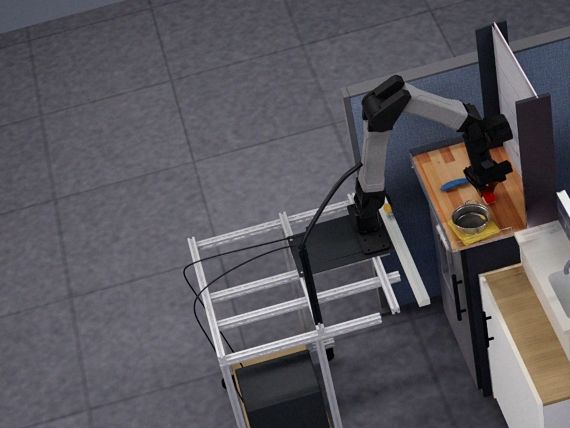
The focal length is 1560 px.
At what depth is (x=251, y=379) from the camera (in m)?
4.14

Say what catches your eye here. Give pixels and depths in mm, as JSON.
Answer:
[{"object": "white cabinet door", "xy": [517, 412], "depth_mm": 4079}, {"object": "silver metal pot", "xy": [467, 224], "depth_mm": 4062}]

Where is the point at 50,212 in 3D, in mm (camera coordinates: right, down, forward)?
(-802, -7, 5343)

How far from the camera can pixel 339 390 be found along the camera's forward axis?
4529 millimetres

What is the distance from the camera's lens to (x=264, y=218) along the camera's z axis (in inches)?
202.09

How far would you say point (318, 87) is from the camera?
560.3 cm

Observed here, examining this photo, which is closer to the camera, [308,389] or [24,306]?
[308,389]

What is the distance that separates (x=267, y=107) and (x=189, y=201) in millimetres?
522

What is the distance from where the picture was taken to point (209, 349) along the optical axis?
4738 millimetres

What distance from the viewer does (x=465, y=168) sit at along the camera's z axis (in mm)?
4242

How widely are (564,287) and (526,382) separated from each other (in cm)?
28.0

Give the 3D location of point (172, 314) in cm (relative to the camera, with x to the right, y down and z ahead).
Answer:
(-35.0, 31.2, 487.8)

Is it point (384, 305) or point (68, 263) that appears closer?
point (384, 305)

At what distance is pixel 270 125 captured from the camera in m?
5.49

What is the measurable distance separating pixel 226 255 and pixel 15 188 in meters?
0.90

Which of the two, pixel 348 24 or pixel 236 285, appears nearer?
pixel 236 285

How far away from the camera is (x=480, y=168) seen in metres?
4.02

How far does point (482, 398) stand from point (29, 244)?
1689 mm
